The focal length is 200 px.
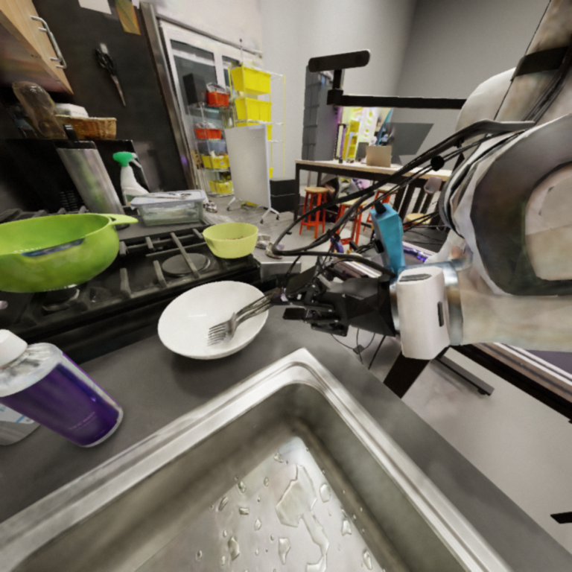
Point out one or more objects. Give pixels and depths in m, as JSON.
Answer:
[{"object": "stove grate", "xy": [85, 304], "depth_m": 0.307}, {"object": "silver thermos", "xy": [80, 166], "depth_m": 0.471}, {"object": "cabinet door", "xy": [12, 24], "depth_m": 0.416}]

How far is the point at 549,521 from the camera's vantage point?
0.748 metres

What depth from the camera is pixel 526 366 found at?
0.305m

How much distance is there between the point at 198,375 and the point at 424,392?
133.3cm

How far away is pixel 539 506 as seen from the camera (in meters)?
0.779

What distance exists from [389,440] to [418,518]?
0.064m

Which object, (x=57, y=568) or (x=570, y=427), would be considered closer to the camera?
(x=57, y=568)

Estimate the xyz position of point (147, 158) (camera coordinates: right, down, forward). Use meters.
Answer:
(-0.938, -0.862, 1.320)

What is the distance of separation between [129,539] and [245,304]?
0.340 m

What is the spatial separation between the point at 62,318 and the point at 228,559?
0.403 m

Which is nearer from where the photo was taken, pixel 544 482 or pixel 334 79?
pixel 334 79

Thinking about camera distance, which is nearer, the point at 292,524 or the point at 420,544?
the point at 420,544

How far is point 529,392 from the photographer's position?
1.018ft

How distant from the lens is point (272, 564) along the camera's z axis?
24.8 cm

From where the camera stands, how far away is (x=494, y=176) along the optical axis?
0.132m

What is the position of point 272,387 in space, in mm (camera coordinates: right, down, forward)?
(-20, 157, 301)

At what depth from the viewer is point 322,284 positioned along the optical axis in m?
0.244

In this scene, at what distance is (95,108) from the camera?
1105 millimetres
